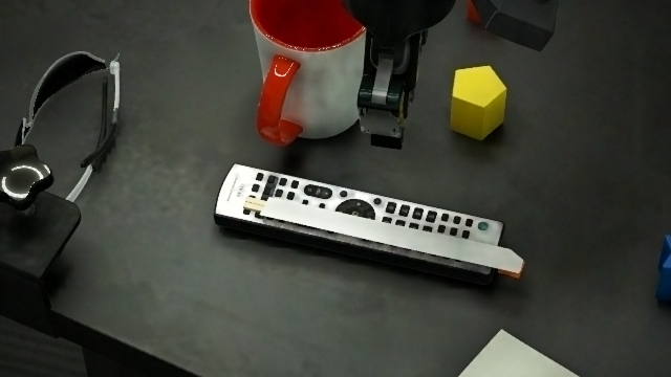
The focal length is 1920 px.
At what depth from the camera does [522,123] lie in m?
1.44

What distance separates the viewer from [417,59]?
4.009 ft

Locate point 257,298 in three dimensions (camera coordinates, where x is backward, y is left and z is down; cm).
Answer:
(-134.3, 5.5, 7.8)

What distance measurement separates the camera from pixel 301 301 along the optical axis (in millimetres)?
1342

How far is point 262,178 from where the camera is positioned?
1.38 meters

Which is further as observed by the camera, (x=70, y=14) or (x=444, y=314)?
(x=70, y=14)

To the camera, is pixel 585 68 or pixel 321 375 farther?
pixel 585 68

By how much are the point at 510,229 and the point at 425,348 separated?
0.12 meters

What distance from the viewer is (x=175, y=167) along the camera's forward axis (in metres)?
1.41

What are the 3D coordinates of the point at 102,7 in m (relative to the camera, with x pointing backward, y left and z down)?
(-1.510, 0.184, -0.143)

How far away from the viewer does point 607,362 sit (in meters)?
1.31

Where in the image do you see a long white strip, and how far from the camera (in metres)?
[285, 209], 1.357 metres

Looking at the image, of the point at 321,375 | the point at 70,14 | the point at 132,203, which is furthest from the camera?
the point at 70,14

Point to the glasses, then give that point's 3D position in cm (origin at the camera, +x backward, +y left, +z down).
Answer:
(85, 61), at (-145.2, 19.0, -9.7)

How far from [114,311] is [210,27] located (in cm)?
27.0

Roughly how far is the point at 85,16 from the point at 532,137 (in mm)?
365

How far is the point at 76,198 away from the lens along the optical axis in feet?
4.58

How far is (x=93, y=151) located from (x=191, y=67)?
0.12 metres

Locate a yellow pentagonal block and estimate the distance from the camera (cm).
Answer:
(475,122), 141.1 cm

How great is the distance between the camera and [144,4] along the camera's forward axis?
151.1 centimetres
